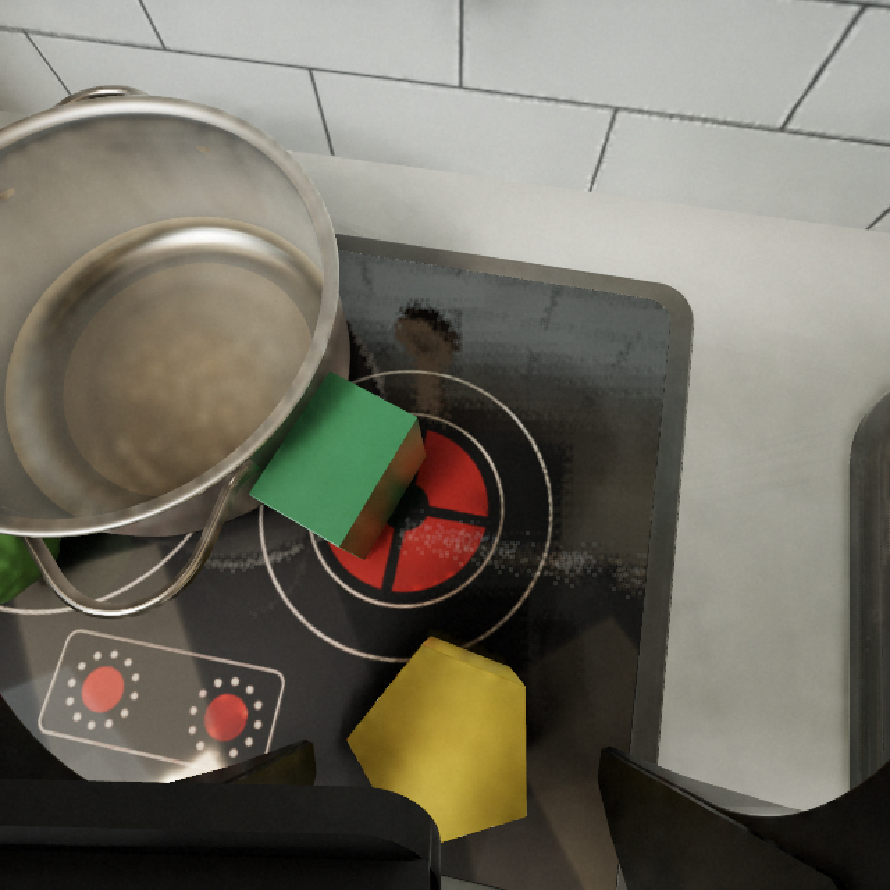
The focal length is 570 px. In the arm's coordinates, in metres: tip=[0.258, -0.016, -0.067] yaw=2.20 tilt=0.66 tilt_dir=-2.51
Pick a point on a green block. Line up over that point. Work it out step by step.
Green block: at (341, 447)
Going straight down, the gripper lands at: (456, 746)
Gap right in the image ≈ -0.029 m
Gap up in the image ≈ 0.076 m
Image right, in the arm's axes = (cos(yaw), sin(yaw)) = (cos(2.20), sin(2.20)) = (-0.589, 0.808)
Image up, in the arm's axes = (-sin(yaw), cos(yaw)) = (-0.808, -0.589)
Move = gap right × image right + gap up × image up = -0.029 × (-0.589, 0.808) + 0.076 × (-0.808, -0.589) = (-0.044, -0.068) m
Target = tip + move = (0.258, -0.016) + (-0.044, -0.068) = (0.214, -0.084) m
Distance to move = √((-0.044)² + (-0.068)²) = 0.081 m
Lined up before the move (within 0.02 m)? 0.081 ≥ 0.02, so no
